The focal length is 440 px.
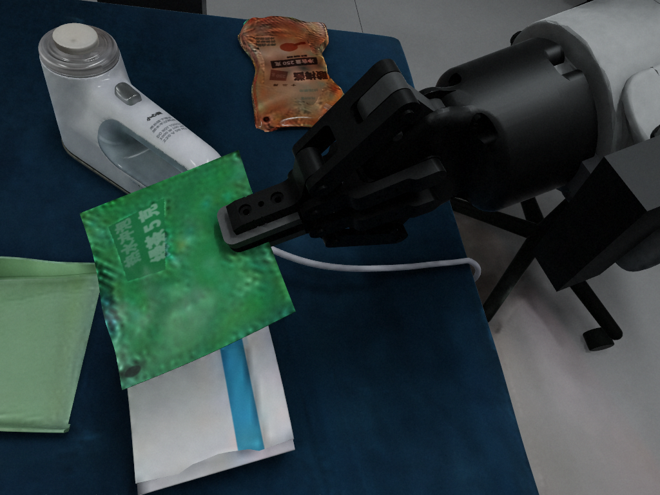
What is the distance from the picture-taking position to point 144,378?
0.20 m

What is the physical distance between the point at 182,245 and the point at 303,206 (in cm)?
6.5

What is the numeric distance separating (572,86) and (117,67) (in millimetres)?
321

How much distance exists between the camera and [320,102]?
19.27 inches

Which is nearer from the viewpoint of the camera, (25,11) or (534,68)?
(534,68)

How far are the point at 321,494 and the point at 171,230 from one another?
20.8cm

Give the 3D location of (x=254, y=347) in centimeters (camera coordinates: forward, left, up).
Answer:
(30.5, 5.2, -6.8)

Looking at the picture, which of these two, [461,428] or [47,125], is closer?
[461,428]

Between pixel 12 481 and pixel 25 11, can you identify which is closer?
pixel 12 481

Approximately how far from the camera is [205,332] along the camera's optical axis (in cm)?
20.7

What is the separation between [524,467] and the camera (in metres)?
0.34

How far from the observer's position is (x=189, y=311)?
0.688 feet

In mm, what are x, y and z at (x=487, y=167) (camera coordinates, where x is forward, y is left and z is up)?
(205, -73, 37)

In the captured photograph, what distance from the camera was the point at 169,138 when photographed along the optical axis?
1.051 ft

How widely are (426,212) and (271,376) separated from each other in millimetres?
152

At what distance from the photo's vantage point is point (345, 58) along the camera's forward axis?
55.6 cm

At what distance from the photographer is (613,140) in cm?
19.3
